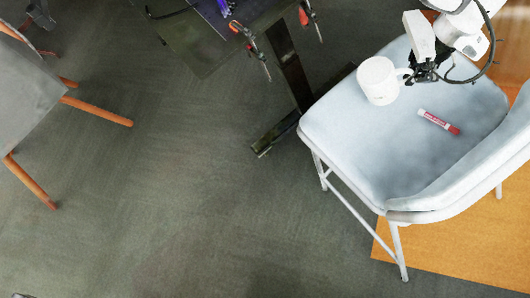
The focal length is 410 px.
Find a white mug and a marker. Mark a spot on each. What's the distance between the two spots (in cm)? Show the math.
White mug: at (372, 74), depth ≈ 104.8 cm
Marker: at (425, 115), depth ≈ 110.6 cm
Gap across the image ≈ 18.5 cm
Depth gap = 110.6 - 104.8 = 5.8 cm
Distance = √(gap across the image² + depth gap²) = √(18.5² + 5.8²) = 19.4 cm
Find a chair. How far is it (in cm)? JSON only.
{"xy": [17, 107], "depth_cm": 166.5}
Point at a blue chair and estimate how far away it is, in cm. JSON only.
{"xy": [381, 160], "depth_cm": 109.4}
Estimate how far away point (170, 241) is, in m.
1.843
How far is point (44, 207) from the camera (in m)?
2.115
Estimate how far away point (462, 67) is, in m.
1.113
